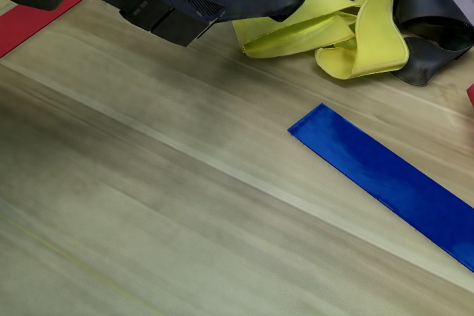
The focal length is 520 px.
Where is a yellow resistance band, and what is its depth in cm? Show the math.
Position in the image: (314, 20)
Edge pixels: (246, 55), (392, 19)
Size in pixels = √((392 - 246)² + (55 - 19)²) = 150 px
Actual size ≈ 15.3 cm
Depth = focal length × actual size / size in pixels = 520 × 15.3 / 150 = 53.0 cm
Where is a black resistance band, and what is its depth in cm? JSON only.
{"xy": [424, 12], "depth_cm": 53.2}
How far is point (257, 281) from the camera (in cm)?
36.7
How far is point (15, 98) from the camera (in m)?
0.471
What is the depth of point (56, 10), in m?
0.555
